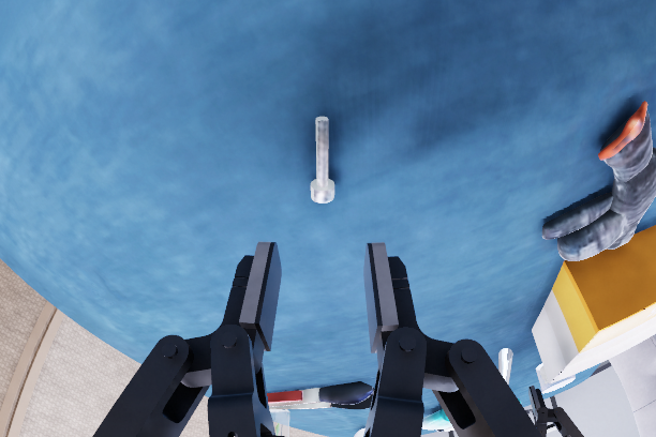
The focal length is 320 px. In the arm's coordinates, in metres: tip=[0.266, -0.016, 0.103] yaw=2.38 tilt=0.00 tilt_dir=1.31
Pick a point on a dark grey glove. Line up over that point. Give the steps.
Dark grey glove: pixel (632, 138)
Where the gripper would land: (323, 198)
Gap right in the picture ≈ 0.169 m
Gap up in the picture ≈ 0.046 m
Picture right, in the arm's axes = (cos(yaw), sin(yaw)) = (cos(2.38), sin(2.38)) = (-0.724, 0.690)
Picture up, in the arm's axes = (-sin(yaw), cos(yaw)) = (-0.690, -0.724)
Move = gap right * picture right + gap up * picture up = 0.169 * (-0.724, 0.690) + 0.046 * (-0.690, -0.724) = (-0.154, 0.083) m
New position = tip + move = (0.266, -0.016) + (-0.154, 0.083) = (0.112, 0.067) m
Distance to move = sqrt((-0.154)^2 + 0.083^2) = 0.175 m
Already lined up (within 0.02 m)? 0.175 >= 0.02, so no
